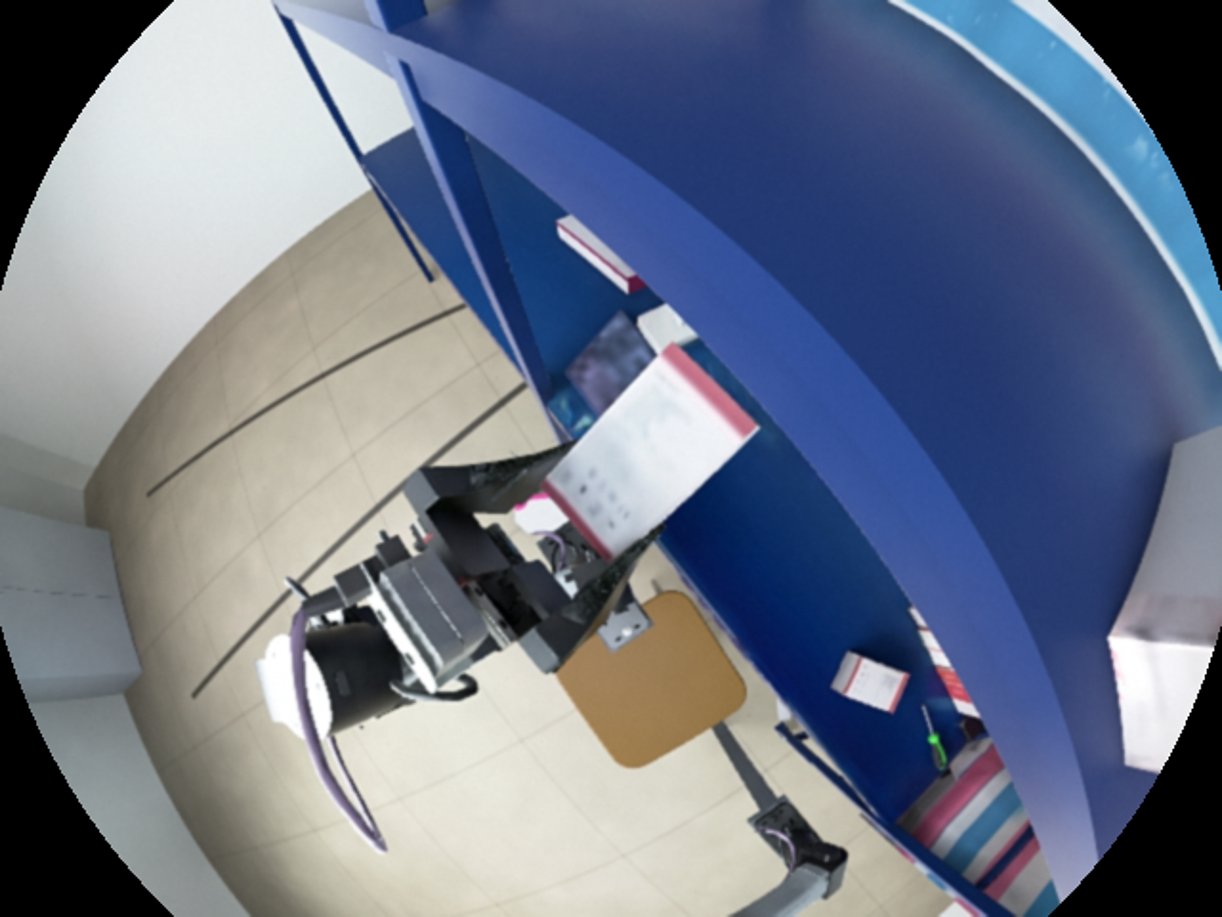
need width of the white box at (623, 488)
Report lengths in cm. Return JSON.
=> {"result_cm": 7.0}
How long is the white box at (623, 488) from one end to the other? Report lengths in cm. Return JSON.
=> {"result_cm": 12.2}
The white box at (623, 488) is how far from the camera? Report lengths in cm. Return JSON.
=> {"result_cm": 25.8}
